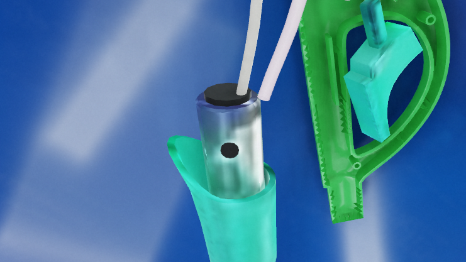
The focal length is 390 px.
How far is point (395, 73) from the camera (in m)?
0.113
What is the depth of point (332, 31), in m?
0.116
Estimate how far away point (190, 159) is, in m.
0.072
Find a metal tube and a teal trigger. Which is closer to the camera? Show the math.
Metal tube: at (227, 118), depth ≈ 5.8 cm
Teal trigger: at (375, 70), depth ≈ 10.8 cm
Comparison: 5.8 < 10.8
Closer to the camera: metal tube
